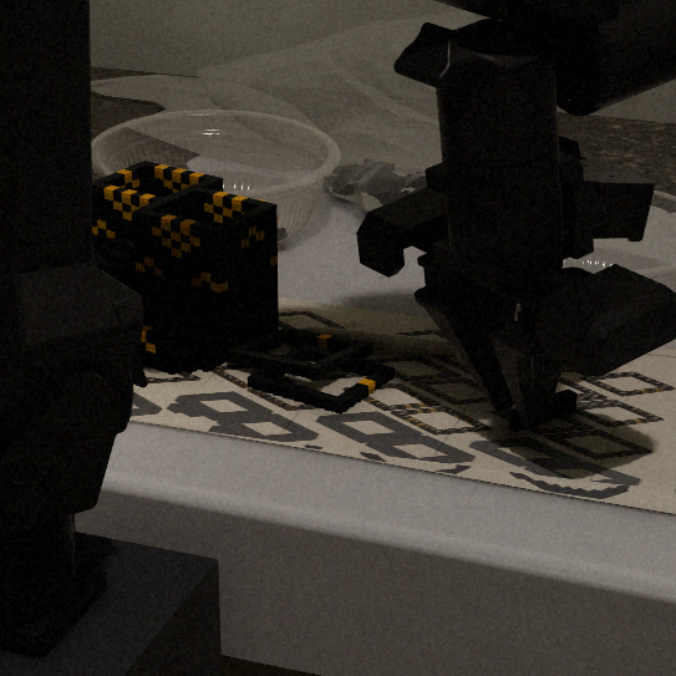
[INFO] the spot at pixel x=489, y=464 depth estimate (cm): 90
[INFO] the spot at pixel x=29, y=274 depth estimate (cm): 72
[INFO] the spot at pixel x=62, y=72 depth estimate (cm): 70
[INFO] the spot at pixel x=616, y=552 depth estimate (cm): 84
